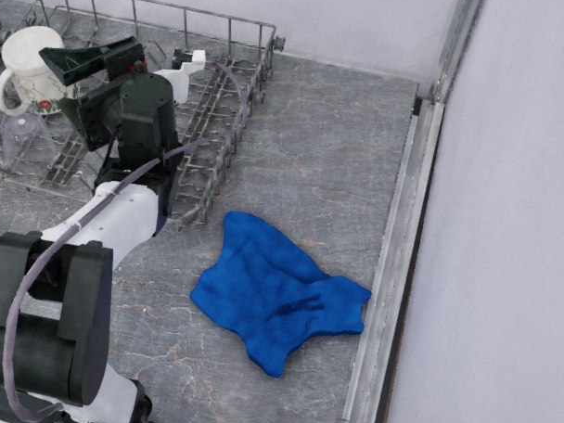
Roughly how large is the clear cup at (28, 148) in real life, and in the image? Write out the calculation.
Real size ≈ 11.1 cm
Edge pixels: (22, 106), (33, 173)
Apparent size = √((33 − 22)² + (173 − 106)²) = 68 px
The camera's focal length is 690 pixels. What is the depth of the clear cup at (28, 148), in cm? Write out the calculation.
Distance = focal length × real size / apparent size = 690 × 11.1 / 68 = 112.6 cm
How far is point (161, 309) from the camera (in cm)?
101.2
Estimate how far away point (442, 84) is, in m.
1.251
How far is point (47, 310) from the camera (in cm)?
102.0
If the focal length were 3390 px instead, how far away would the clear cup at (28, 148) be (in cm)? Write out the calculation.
Distance = focal length × real size / apparent size = 3390 × 11.1 / 68 = 553.4 cm
